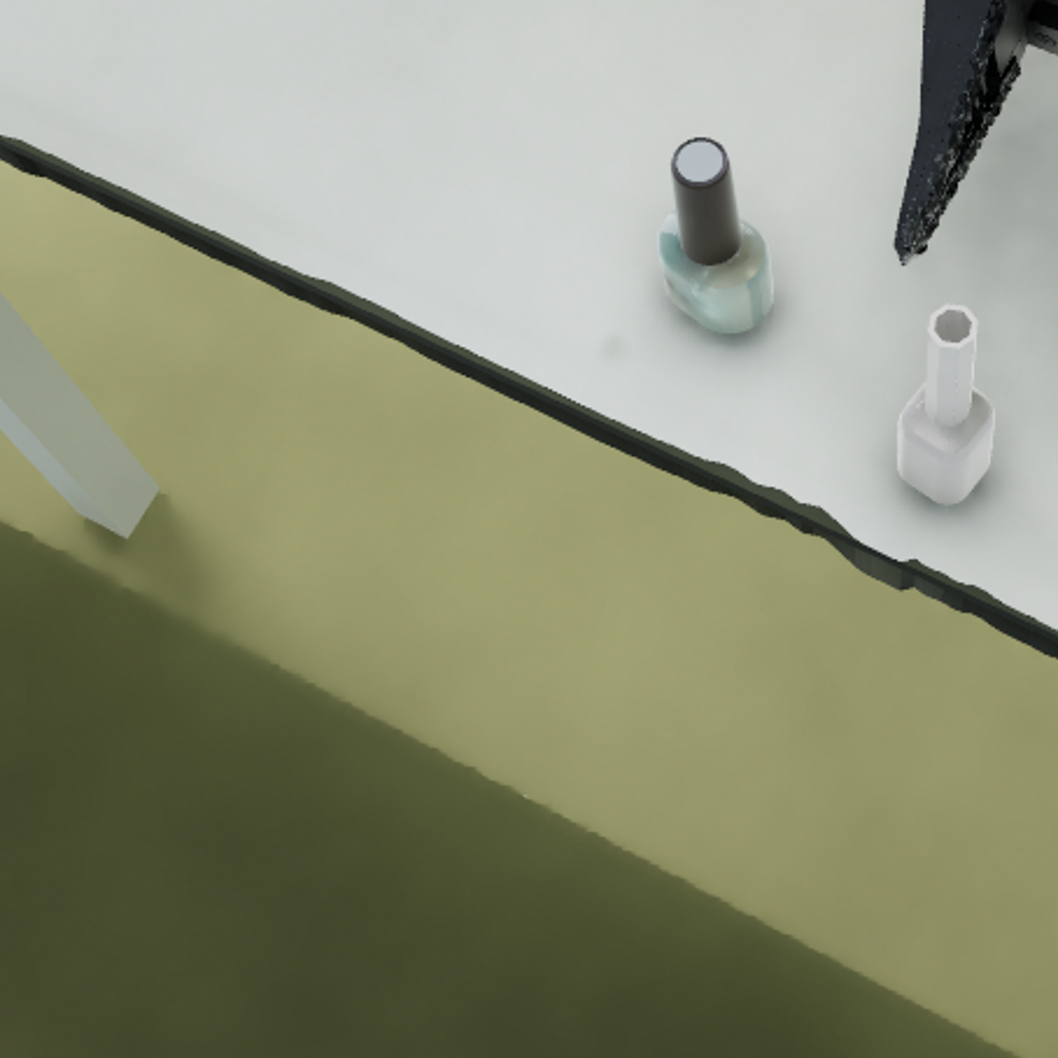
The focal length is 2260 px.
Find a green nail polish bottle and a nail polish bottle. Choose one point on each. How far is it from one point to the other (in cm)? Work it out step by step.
Green nail polish bottle: at (739, 278), depth ≈ 62.8 cm
Nail polish bottle: at (942, 432), depth ≈ 59.3 cm
Gap in the image plane ≈ 6.7 cm
Depth gap = 62.8 − 59.3 = 3.5 cm
Total distance = √(gap in the image plane² + depth gap²) = √(6.7² + 3.5²) = 7.6 cm
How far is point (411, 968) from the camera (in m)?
1.354
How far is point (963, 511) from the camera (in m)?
0.628
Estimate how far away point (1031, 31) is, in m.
0.614
